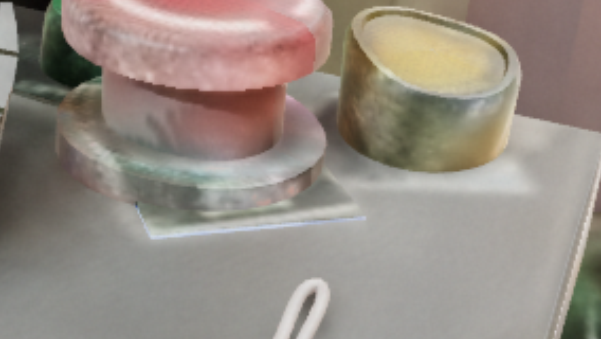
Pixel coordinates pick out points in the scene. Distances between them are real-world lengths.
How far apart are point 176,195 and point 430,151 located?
0.04 metres

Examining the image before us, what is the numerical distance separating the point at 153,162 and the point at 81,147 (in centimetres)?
1.1

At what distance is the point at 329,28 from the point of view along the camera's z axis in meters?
0.18

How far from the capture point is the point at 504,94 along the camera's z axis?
19.9cm

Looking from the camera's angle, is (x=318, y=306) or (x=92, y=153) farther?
(x=92, y=153)

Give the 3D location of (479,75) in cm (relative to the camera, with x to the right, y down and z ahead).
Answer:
(2.9, -1.5, 20.4)

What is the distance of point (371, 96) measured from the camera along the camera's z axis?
0.20 metres

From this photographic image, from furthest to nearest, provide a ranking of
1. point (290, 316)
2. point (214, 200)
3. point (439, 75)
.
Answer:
point (439, 75)
point (214, 200)
point (290, 316)

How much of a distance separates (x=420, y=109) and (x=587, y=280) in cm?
116.6

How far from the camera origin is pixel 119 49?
0.563ft

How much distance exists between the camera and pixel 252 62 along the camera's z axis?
0.565 feet

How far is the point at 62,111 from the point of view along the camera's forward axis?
0.636ft

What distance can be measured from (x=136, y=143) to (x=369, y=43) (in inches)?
1.79

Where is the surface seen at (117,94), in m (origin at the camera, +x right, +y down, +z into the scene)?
(-0.027, -0.011, 0.184)

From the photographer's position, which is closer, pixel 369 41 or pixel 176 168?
pixel 176 168

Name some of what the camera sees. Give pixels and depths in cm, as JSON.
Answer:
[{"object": "yellow button", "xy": [390, 98], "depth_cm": 19.6}, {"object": "red button", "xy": [235, 34], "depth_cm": 17.2}]

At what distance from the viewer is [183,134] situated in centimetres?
18.2

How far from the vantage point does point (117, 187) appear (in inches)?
7.11
